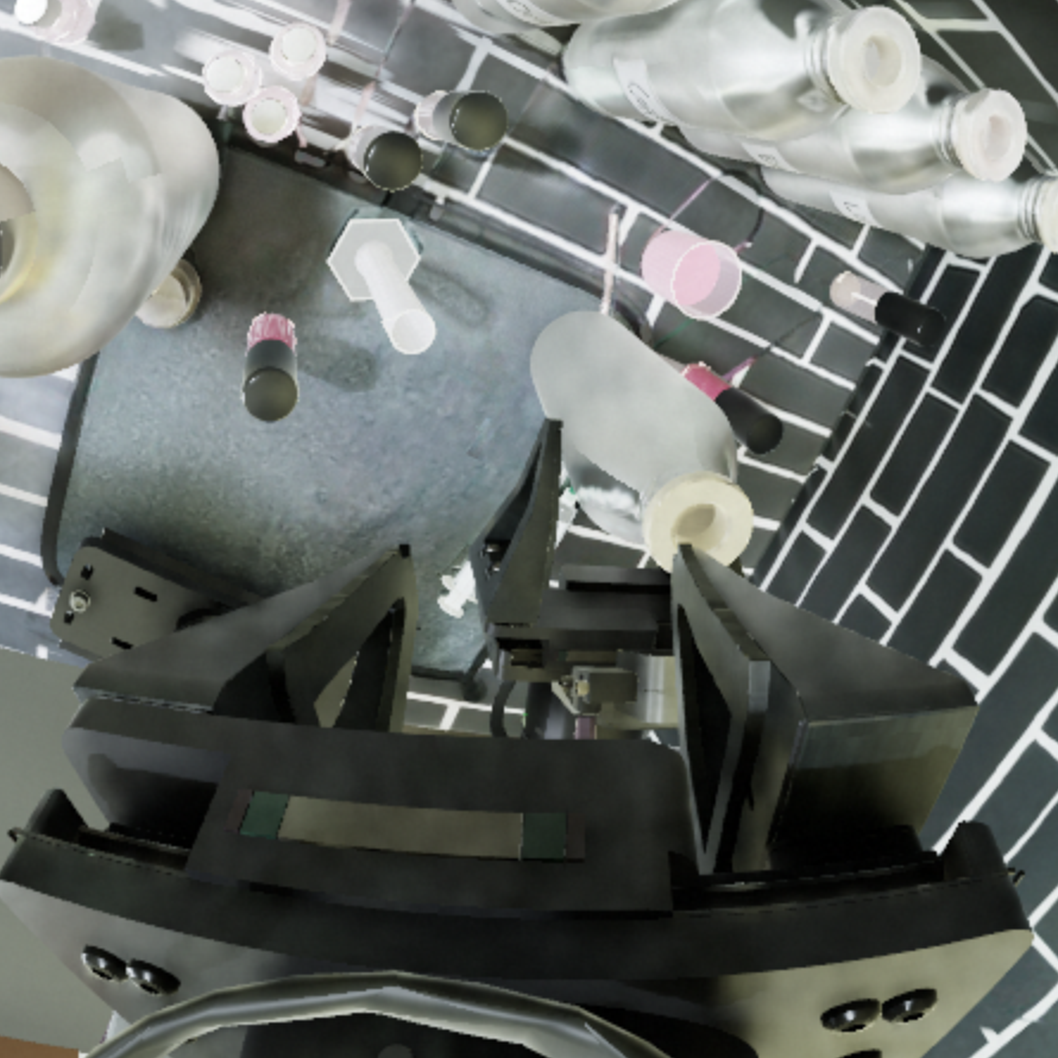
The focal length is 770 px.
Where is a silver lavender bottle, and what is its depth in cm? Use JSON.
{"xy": [607, 441], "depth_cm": 26.0}
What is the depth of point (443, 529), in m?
0.47
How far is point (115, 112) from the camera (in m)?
0.16
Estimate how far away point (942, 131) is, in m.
0.24
